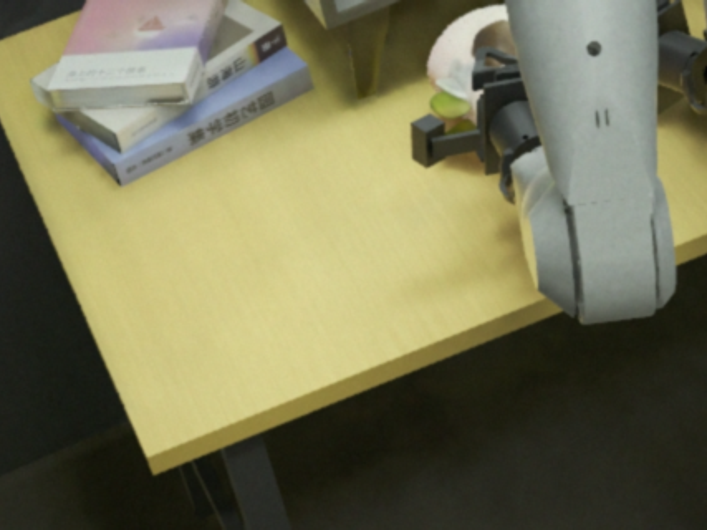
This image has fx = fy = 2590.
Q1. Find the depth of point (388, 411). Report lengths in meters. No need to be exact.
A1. 3.6 metres.

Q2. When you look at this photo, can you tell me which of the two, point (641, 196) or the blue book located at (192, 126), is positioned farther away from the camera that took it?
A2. The blue book located at (192, 126).

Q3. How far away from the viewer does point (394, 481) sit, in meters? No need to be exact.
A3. 3.4 metres.

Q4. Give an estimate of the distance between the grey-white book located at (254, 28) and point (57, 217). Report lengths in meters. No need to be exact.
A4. 0.3 metres.

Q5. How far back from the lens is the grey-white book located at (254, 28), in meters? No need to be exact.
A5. 2.9 metres.

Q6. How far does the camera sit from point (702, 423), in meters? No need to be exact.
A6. 3.4 metres.

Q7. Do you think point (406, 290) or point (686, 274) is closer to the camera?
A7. Point (406, 290).

